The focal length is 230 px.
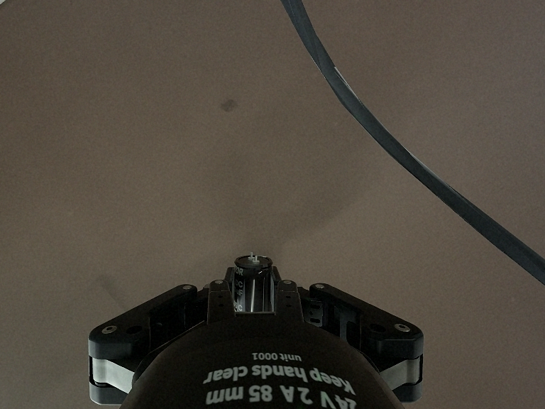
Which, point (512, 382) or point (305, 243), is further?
point (512, 382)

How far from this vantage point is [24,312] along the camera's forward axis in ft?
0.656

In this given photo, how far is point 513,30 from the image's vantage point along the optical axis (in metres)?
0.246

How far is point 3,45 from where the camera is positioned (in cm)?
19.1

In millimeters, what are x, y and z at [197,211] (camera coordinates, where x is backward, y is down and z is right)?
(-216, 7, -75)

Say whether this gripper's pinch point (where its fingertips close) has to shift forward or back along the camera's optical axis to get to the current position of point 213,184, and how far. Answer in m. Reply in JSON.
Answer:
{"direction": "forward", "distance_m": 0.030}

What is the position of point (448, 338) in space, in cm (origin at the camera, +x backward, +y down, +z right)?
(-25.1, 13.4, 17.2)

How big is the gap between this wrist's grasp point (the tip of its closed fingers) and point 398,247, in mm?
149

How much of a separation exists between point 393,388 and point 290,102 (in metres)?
0.214

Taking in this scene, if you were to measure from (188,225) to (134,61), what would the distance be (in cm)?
16.5

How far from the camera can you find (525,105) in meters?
0.250

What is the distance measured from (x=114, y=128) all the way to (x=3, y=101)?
11.0 cm

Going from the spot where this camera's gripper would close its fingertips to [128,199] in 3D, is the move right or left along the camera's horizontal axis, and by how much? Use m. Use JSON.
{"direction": "left", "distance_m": 0.123}

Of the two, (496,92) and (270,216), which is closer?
(270,216)

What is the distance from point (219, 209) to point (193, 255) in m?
0.051

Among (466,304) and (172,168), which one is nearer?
(172,168)

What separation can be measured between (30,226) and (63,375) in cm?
15.2

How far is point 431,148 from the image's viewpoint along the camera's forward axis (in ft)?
0.791

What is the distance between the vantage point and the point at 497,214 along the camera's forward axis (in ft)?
0.824

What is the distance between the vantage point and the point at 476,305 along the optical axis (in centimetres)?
25.3

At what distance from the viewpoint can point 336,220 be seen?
9.15 inches

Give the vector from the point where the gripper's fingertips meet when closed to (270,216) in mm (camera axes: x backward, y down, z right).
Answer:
(-38, -48, 14)

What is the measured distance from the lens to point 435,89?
0.788ft

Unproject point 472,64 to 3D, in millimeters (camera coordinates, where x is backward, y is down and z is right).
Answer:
(-243, -134, 186)

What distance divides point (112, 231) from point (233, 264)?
4.82 inches
